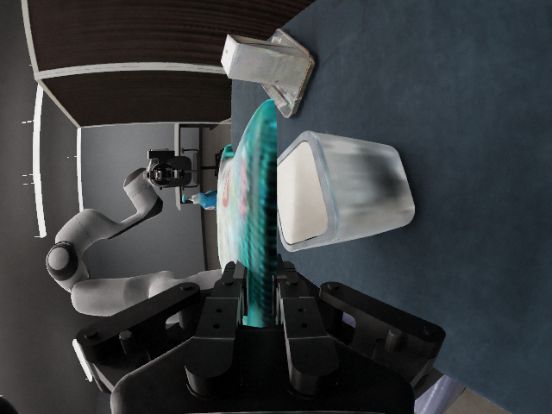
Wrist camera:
(1) Estimate the true distance between the white bin at x=352, y=206 and the silver metal tray at x=290, y=102. Give it in centimeters.
Solution: 46.1 cm
(2) Please report the distance between the lens and the silver metal tray at x=290, y=102. Give it in centimeters.
Solution: 64.8 cm
(3) More than 90 cm between the camera and the white cardboard box at x=253, y=64?
Solution: Nope
(4) Can you tell if the white bin at x=352, y=206 is more than 41 cm away from the camera?
Solution: Nope
